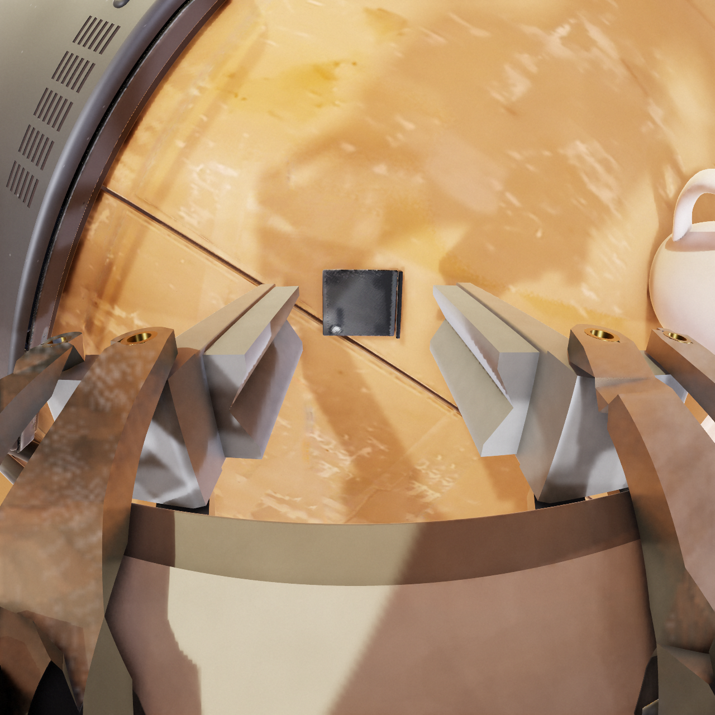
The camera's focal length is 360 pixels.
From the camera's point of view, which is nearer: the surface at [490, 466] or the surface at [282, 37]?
The surface at [282, 37] is closest.
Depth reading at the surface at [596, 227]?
Roughly 10.9 cm.
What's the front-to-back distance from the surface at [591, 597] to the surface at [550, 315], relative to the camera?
Just about 10.9 cm.
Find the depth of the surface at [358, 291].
The depth is 11.9 cm.
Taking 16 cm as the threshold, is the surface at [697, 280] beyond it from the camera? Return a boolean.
False
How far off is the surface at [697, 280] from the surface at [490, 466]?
Roughly 11.8 cm in a straight line.
